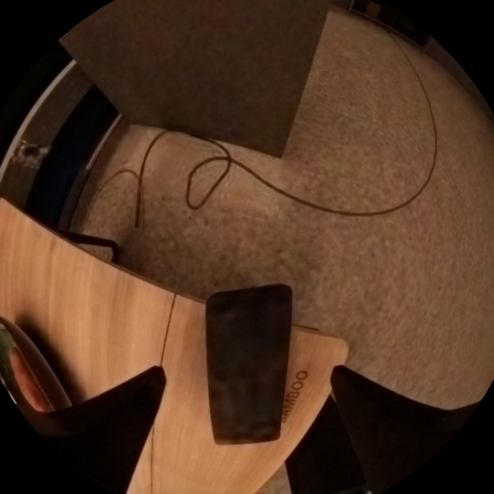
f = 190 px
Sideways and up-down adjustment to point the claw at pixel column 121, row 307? 10.0cm left, then 0.8cm up.
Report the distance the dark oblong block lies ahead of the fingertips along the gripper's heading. 2.7cm.
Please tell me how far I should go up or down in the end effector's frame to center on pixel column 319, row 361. 3.2cm down.
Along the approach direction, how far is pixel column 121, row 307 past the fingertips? 5.4cm.
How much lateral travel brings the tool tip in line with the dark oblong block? 0.5cm right.
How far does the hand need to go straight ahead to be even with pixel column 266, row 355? 2.7cm.
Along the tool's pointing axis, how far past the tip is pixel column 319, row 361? 4.8cm.
